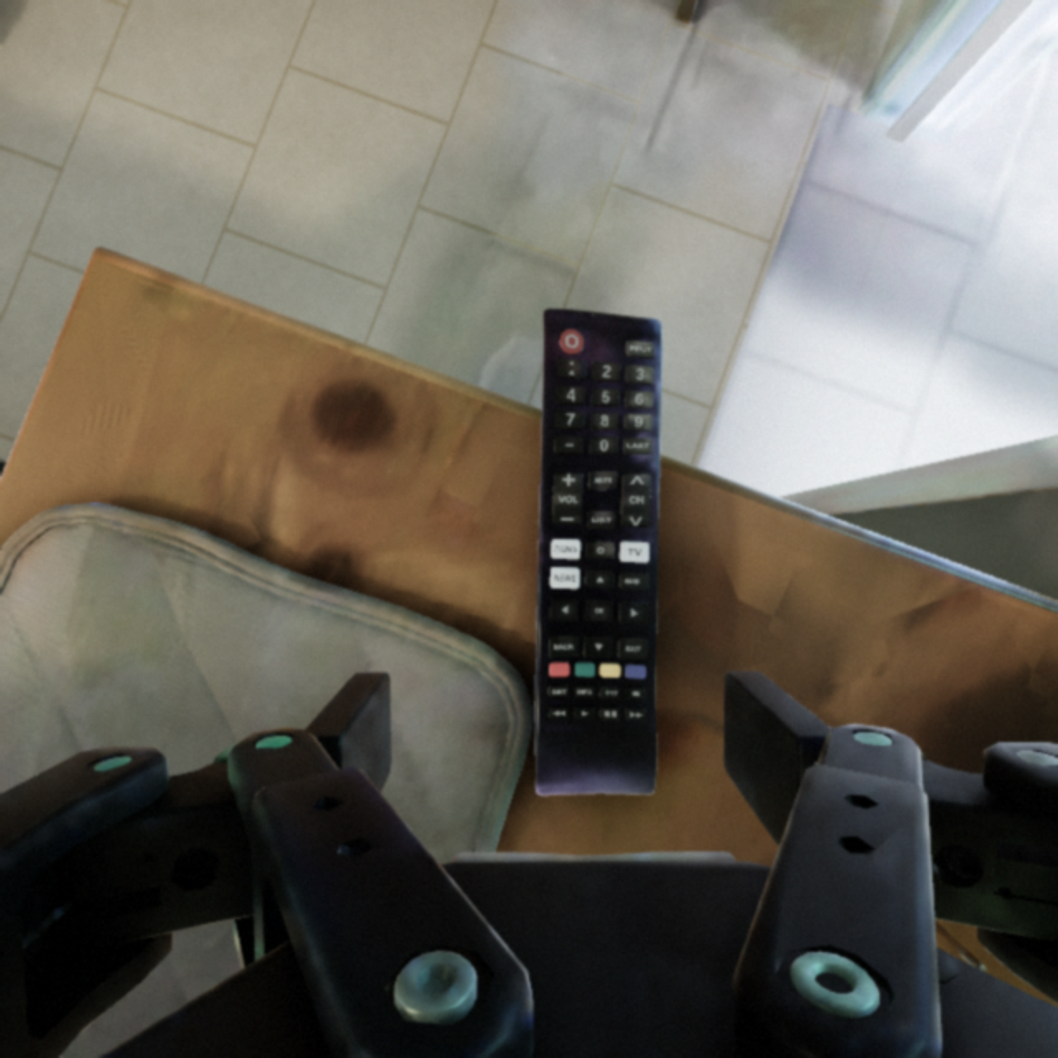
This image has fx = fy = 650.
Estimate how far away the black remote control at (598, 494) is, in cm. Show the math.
True span ≈ 17.1 cm
Edges: (595, 793), (601, 312)
Span in pixels = √((601 − 595)² + (793 − 312)²) = 481 px
Distance from the camera = focal length × true span / span in pixels = 650 × 17.1 / 481 = 23.1 cm
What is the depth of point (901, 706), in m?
0.257
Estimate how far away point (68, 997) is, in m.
0.073
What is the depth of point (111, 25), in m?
1.164
